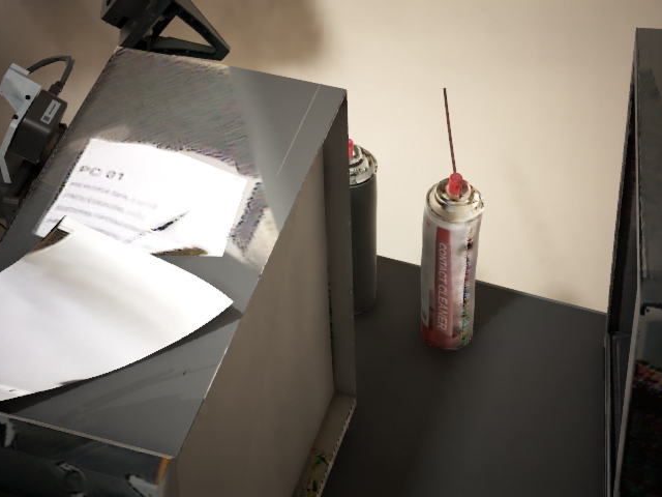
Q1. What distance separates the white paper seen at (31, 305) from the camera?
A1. 3.9 feet

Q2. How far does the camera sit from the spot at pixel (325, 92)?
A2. 4.3 feet

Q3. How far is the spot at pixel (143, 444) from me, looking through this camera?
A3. 3.7 feet

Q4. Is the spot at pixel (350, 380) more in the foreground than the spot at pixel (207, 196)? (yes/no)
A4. No

